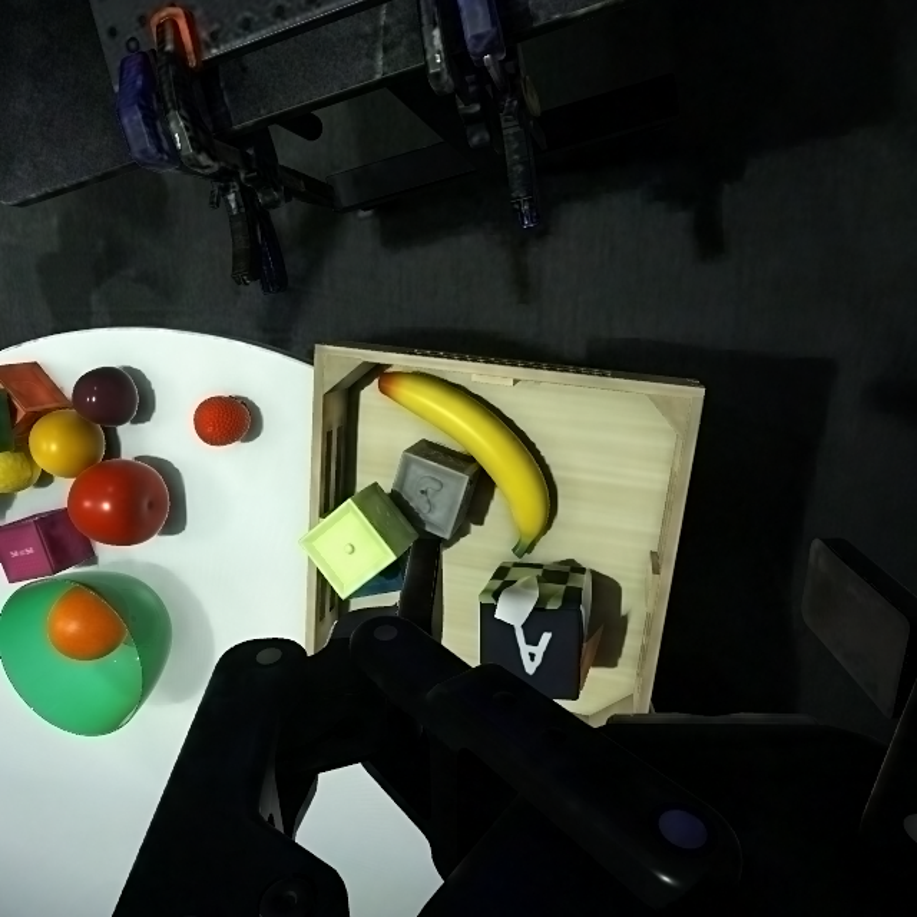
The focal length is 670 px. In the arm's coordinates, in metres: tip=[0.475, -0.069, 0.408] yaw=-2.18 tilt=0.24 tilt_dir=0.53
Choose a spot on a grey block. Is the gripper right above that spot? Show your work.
Grey block: at (437, 479)
Where the gripper would land: (620, 388)
Gap right in the picture ≈ -0.131 m
Gap up in the picture ≈ -0.064 m
Picture right, in the arm's axes = (cos(yaw), sin(yaw)) = (cos(-2.18), sin(-2.18)) = (-0.572, -0.820)
Picture up, in the arm's axes = (-sin(yaw), cos(yaw)) = (0.820, -0.572)
Move = gap right × picture right + gap up × picture up = -0.131 × (-0.572, -0.820) + (-0.064) × (0.820, -0.572) = (0.022, 0.144) m
New position = tip + move = (0.475, -0.069) + (0.022, 0.144) = (0.497, 0.075) m
Distance to move = √(0.022² + 0.144²) = 0.146 m
Lined up (within 0.02 m)? 0.146 ≥ 0.02, so no
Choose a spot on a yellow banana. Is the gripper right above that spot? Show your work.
Yellow banana: at (453, 417)
Where the gripper would land: (620, 388)
Gap right in the picture ≈ -0.121 m
Gap up in the picture ≈ -0.020 m
Picture right, in the arm's axes = (cos(yaw), sin(yaw)) = (cos(-2.18), sin(-2.18)) = (-0.572, -0.820)
Picture up, in the arm's axes = (-sin(yaw), cos(yaw)) = (0.820, -0.572)
Move = gap right × picture right + gap up × picture up = -0.121 × (-0.572, -0.820) + (-0.020) × (0.820, -0.572) = (0.053, 0.111) m
New position = tip + move = (0.475, -0.069) + (0.053, 0.111) = (0.528, 0.042) m
Distance to move = √(0.053² + 0.111²) = 0.123 m
Lined up (within 0.02 m)? 0.123 ≥ 0.02, so no
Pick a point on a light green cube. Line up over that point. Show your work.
Light green cube: at (346, 538)
Where the gripper would land: (620, 388)
Gap right in the picture ≈ -0.183 m
Gap up in the picture ≈ -0.096 m
Picture right, in the arm's axes = (cos(yaw), sin(yaw)) = (cos(-2.18), sin(-2.18)) = (-0.572, -0.820)
Picture up, in the arm's axes = (-sin(yaw), cos(yaw)) = (0.820, -0.572)
Move = gap right × picture right + gap up × picture up = -0.183 × (-0.572, -0.820) + (-0.096) × (0.820, -0.572) = (0.026, 0.205) m
New position = tip + move = (0.475, -0.069) + (0.026, 0.205) = (0.501, 0.136) m
Distance to move = √(0.026² + 0.205²) = 0.207 m
Lined up before moving (within 0.02 m)? 0.207 ≥ 0.02, so no
